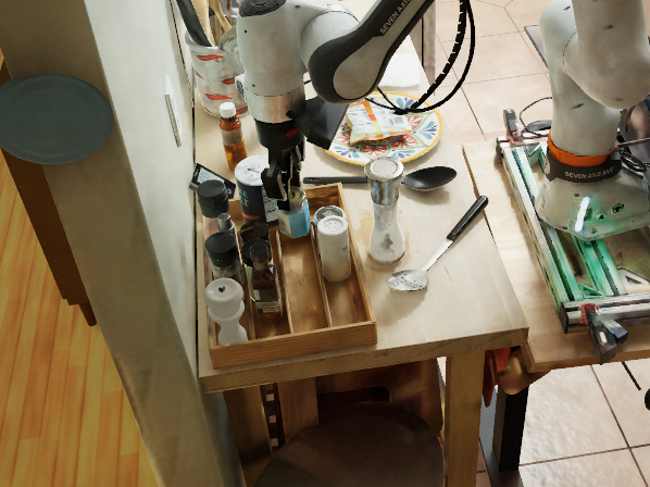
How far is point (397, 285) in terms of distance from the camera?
4.703 feet

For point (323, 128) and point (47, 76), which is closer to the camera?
point (47, 76)

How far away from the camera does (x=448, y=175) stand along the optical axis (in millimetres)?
1630

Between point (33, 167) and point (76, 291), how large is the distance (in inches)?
18.41

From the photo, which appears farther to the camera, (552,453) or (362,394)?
(552,453)

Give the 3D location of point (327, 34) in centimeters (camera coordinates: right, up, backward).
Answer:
(0.4, 28.1, -114.5)

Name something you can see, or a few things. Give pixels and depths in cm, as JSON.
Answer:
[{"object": "white grinder", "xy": [226, 302], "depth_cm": 126.9}, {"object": "white shaker", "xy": [338, 265], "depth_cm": 143.2}, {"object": "black spoon", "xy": [423, 178], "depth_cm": 165.5}, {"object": "dark bottle", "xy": [263, 294], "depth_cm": 135.8}]

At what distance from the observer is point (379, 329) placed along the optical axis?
138.6cm

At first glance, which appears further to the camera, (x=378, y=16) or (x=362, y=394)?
(x=362, y=394)

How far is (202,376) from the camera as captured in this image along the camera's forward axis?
134.3 centimetres

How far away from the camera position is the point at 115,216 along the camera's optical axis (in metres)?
1.094

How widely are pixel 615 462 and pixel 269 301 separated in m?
1.282

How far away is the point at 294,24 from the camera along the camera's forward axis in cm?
117.3

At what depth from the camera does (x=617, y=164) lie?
1453 millimetres

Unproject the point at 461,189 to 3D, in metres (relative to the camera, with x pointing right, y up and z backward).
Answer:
(0.262, 0.103, -1.633)

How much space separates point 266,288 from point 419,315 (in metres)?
0.257

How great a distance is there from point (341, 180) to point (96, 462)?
118.4cm

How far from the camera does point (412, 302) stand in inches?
56.09
